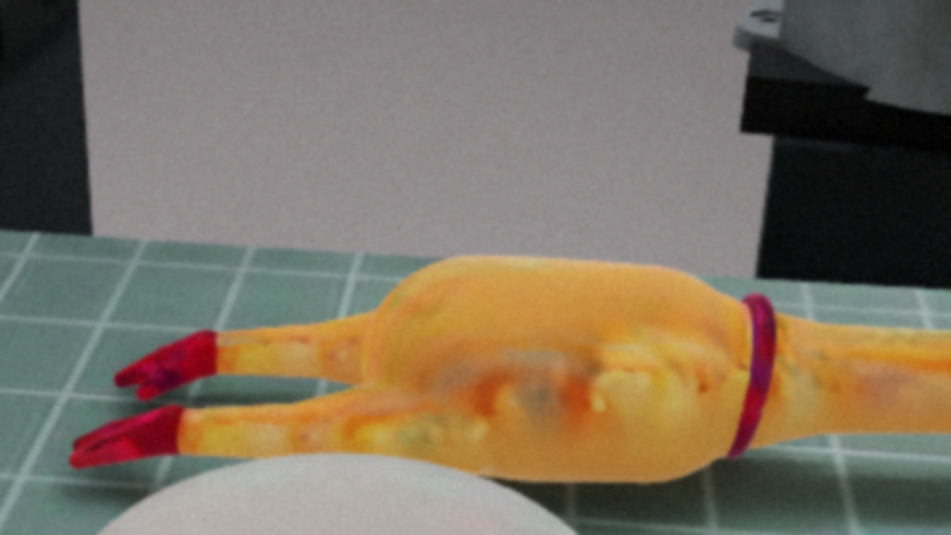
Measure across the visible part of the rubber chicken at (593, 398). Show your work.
Physical span ≈ 6.1 cm
Edges: (590, 482), (598, 262)
Span in the image = sqrt((598 - 590)^2 + (482 - 262)^2) = 220 px
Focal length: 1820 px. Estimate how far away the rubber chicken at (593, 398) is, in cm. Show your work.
Depth = focal length * physical span / span in the image = 1820 * 6.1 / 220 = 50.5 cm
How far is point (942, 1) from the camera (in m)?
0.717
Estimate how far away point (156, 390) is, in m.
0.543
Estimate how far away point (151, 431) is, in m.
0.501
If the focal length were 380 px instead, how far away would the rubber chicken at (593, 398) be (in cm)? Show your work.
Depth = focal length * physical span / span in the image = 380 * 6.1 / 220 = 10.5 cm
